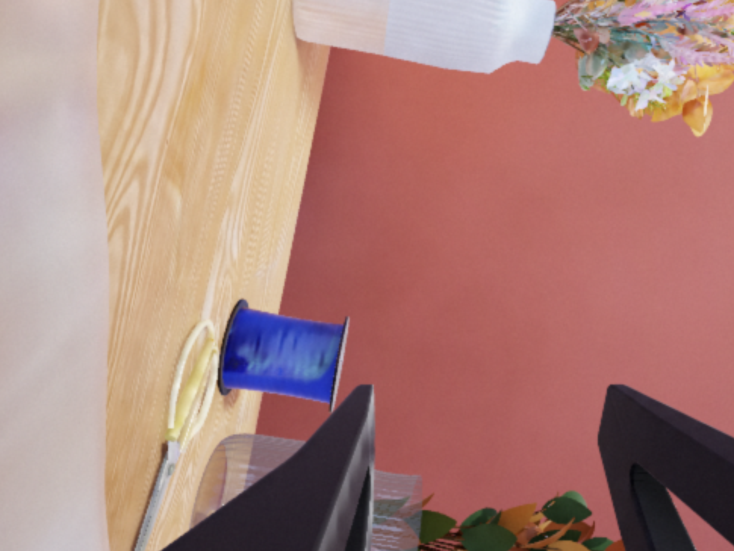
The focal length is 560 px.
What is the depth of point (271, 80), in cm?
48.6
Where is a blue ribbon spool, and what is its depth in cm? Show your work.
Location: (251, 345)
Edge pixels: (220, 345), (341, 366)
Span in the image = √((341 - 220)² + (366 - 345)²) = 123 px
True span ≈ 10.2 cm
Depth = focal length × true span / span in the image = 560 × 10.2 / 123 = 46.4 cm
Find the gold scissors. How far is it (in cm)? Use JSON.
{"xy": [189, 395], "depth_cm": 38.3}
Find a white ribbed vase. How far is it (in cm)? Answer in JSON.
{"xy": [459, 6], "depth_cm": 50.3}
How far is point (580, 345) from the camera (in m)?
1.132
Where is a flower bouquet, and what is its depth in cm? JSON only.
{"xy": [624, 56], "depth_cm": 51.7}
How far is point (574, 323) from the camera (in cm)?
110.6
